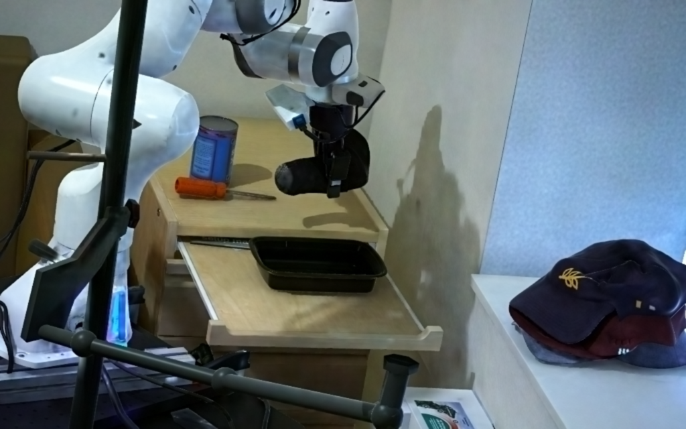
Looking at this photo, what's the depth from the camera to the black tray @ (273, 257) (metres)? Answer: About 3.70 metres.
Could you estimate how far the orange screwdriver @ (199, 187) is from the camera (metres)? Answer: About 3.81 metres.
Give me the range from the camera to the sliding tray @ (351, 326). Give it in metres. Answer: About 3.52 metres.
